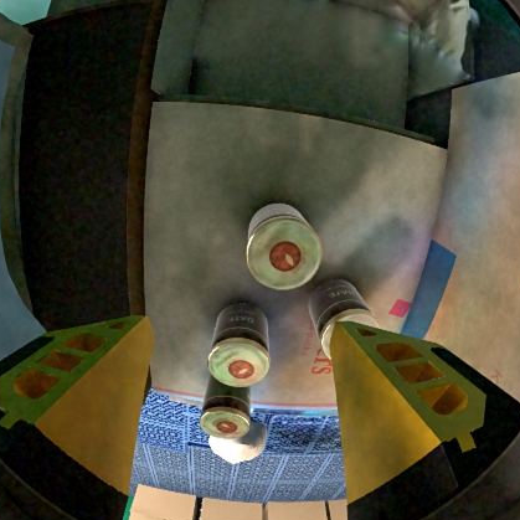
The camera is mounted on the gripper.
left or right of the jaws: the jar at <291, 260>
Right.
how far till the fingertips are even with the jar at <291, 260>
Roughly 82 mm.
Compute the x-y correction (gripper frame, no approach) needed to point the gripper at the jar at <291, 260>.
Move the gripper 29 mm to the right and 21 mm down.
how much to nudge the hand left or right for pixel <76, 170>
It comes to 142 mm to the left.
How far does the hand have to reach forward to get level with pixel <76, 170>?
That'd be 134 mm.
